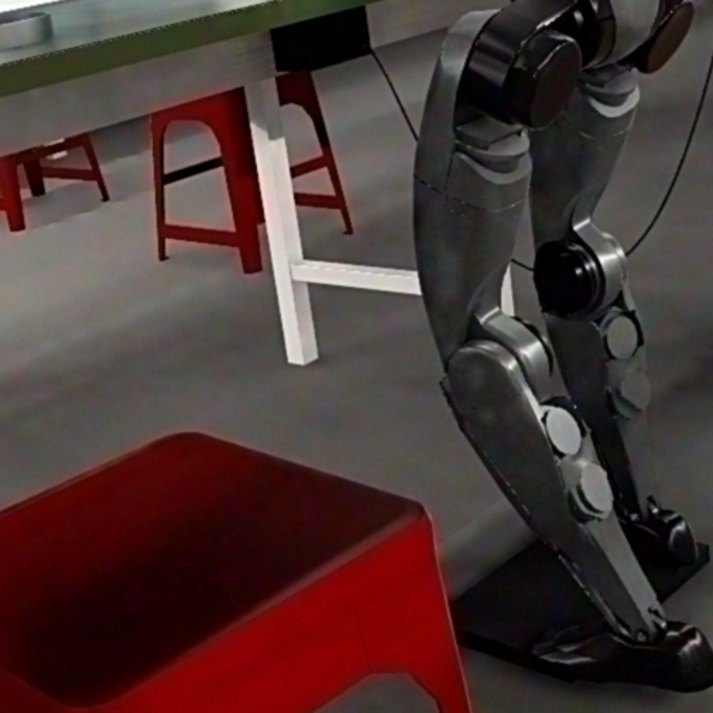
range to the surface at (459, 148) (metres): 1.27
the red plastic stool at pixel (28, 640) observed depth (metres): 0.82
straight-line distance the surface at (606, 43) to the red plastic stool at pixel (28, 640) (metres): 0.76
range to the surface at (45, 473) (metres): 2.19
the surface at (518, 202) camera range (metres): 1.31
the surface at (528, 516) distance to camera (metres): 1.39
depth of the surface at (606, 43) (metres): 1.26
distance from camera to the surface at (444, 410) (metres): 2.21
